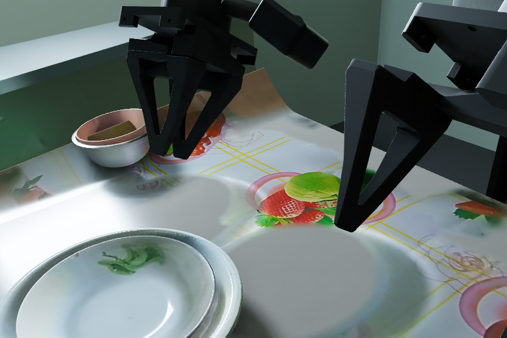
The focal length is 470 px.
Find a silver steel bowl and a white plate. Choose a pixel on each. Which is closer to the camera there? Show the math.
Silver steel bowl: at (136, 145), depth ≈ 64.7 cm
White plate: at (139, 317), depth ≈ 39.9 cm
Comparison: 39.9 < 64.7
Closer: white plate
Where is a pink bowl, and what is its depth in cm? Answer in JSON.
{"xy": [111, 117], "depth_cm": 71.5}
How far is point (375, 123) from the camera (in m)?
0.22
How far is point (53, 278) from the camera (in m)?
0.43
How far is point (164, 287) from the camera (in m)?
0.42
